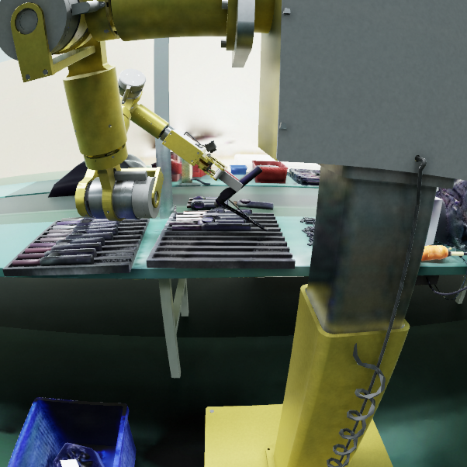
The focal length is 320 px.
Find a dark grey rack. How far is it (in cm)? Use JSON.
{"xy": [205, 254], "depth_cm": 73.3}
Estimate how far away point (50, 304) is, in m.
1.818
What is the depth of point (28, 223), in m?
1.014
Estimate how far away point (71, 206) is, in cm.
120.1
